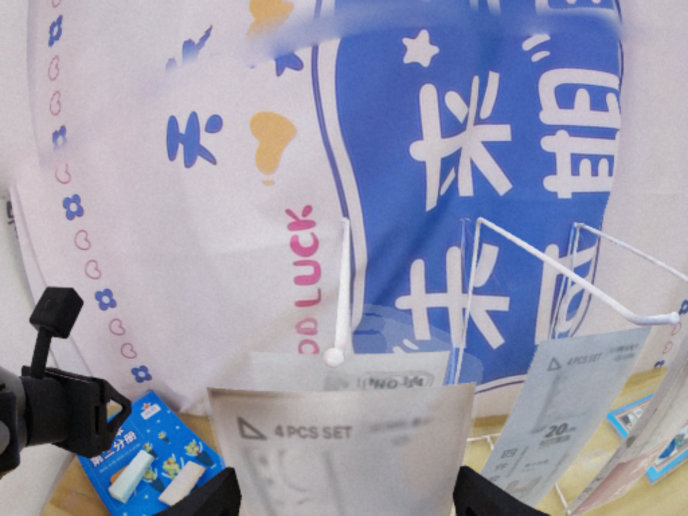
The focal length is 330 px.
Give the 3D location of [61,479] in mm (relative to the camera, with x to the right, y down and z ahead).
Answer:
(-368, 287, 247)

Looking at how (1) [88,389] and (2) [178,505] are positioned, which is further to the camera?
(1) [88,389]

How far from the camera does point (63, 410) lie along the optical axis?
176mm

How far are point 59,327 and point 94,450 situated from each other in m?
0.10

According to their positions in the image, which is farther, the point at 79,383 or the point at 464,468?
the point at 79,383

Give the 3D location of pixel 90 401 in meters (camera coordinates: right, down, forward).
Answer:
(-0.199, 0.113, 0.190)

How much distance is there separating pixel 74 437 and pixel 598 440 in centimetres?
59.2

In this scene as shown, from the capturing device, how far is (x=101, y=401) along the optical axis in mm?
216

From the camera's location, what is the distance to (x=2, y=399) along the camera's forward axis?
0.10 meters

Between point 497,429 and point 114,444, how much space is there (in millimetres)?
511

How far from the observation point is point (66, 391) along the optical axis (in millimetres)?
190

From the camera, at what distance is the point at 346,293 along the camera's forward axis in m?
0.13

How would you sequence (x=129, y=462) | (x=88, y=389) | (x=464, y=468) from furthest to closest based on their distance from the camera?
(x=129, y=462) > (x=88, y=389) > (x=464, y=468)

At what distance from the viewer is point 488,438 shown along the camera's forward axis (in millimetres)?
351

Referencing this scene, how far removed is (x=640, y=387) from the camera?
0.37 metres

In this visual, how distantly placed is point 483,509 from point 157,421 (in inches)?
17.61

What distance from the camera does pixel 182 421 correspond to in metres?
0.37
